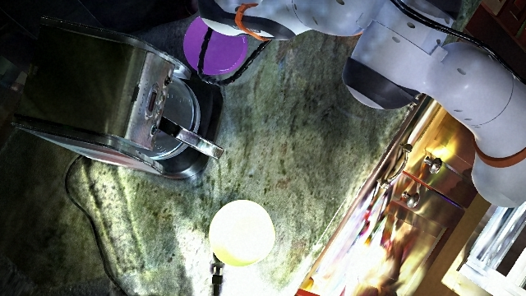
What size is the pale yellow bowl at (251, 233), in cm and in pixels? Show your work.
True span ≈ 11.6 cm
Edge pixels: (212, 248), (270, 219)
Span in pixels = sqrt((270 - 212)^2 + (248 - 219)^2) = 65 px
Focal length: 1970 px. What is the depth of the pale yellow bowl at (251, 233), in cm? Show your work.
Distance = focal length * true span / span in pixels = 1970 * 11.6 / 65 = 351.6 cm
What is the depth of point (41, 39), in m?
3.311
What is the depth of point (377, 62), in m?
2.862
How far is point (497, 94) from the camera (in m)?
2.897
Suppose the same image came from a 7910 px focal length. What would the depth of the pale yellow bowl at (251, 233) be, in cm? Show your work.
Distance = focal length * true span / span in pixels = 7910 * 11.6 / 65 = 1411.6 cm
